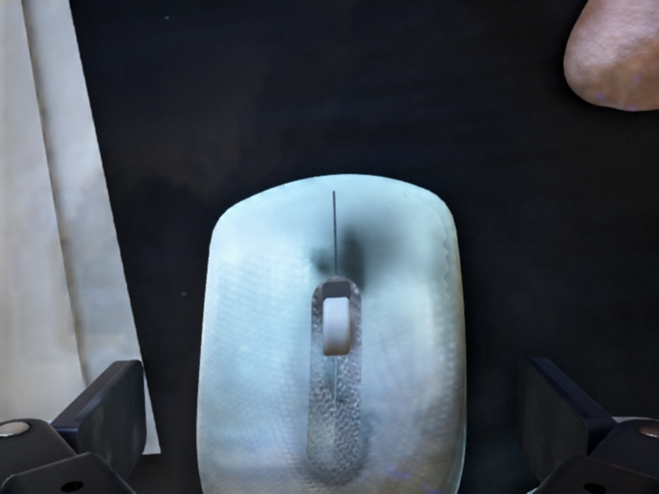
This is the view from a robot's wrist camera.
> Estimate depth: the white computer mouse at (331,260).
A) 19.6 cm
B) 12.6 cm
B)
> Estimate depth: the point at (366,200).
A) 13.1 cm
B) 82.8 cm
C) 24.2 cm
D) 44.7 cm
A)
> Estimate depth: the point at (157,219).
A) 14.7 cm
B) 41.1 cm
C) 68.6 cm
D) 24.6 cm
A)
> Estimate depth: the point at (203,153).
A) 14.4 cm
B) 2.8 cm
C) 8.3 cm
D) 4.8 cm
A)
